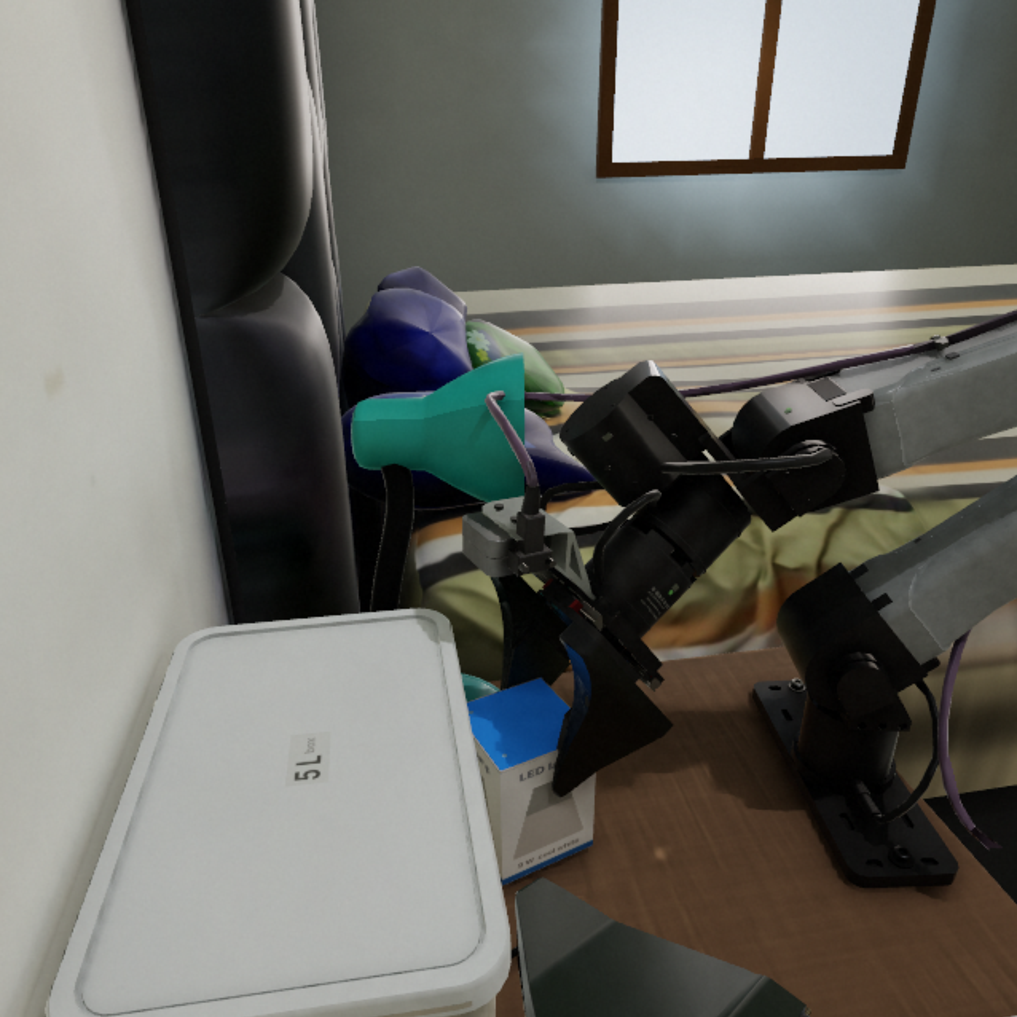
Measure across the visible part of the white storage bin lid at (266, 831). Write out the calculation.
True size ≈ 16.4 cm
Opposite edges: (99, 857), (484, 798)
Apparent size = sqrt((484 - 99)^2 + (857 - 798)^2) = 389 px
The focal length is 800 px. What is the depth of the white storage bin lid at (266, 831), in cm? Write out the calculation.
Depth = focal length * true size / apparent size = 800 * 16.4 / 389 = 33.7 cm
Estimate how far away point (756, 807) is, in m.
0.567
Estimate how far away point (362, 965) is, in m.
0.291
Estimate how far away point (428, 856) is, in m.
0.334
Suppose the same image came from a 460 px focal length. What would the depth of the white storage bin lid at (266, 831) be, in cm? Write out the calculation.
Depth = focal length * true size / apparent size = 460 * 16.4 / 389 = 19.4 cm
